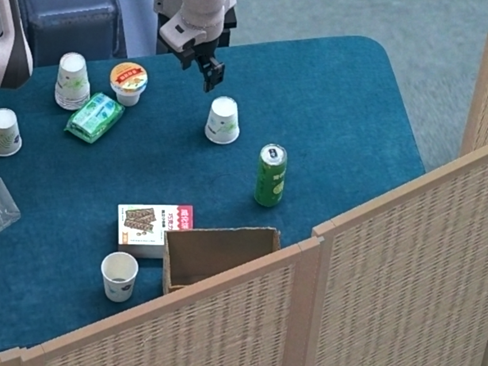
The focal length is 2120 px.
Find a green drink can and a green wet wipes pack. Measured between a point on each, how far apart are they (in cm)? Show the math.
Green drink can: pixel (273, 194), depth ~ 437.7 cm
Green wet wipes pack: pixel (89, 116), depth ~ 450.0 cm
Offset across the image ~ 41.6 cm
Depth offset = 450.0 - 437.7 = 12.3 cm
Distance = sqrt(offset across the image**2 + depth offset**2) = sqrt(41.6**2 + 12.3**2) = 43.4 cm
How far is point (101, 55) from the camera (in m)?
4.81
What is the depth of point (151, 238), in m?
4.29
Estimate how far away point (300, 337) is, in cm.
336.7
